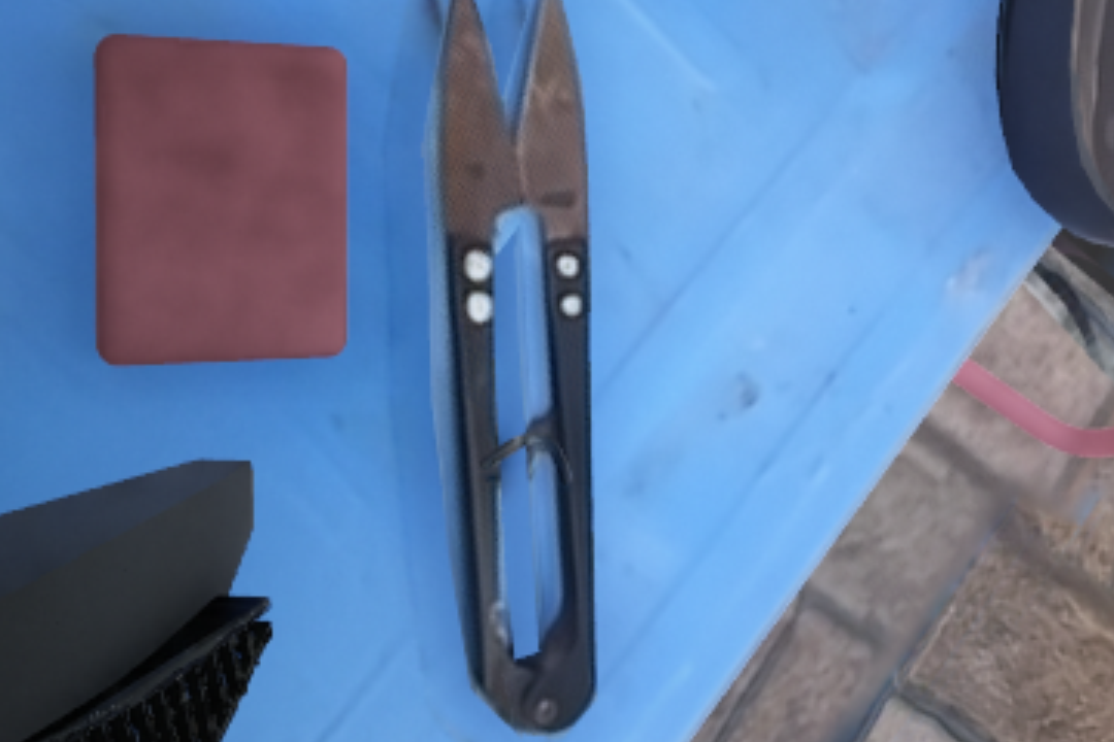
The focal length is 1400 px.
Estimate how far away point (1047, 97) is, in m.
0.294
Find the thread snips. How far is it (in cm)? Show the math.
Location: (484, 140)
Opposite edges: (502, 95), (526, 735)
Size in pixels = √((526 - 502)² + (735 - 95)²) = 640 px
Real size ≈ 11.7 cm
Distance from the camera = focal length × real size / size in pixels = 1400 × 11.7 / 640 = 25.6 cm
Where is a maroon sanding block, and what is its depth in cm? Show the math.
Location: (205, 122)
Opposite edges: (219, 40), (219, 360)
Size in pixels = 360 - 40 = 320 px
Real size ≈ 5.1 cm
Distance from the camera = focal length × real size / size in pixels = 1400 × 5.1 / 320 = 22.3 cm
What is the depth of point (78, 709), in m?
0.135
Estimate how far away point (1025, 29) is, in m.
0.298
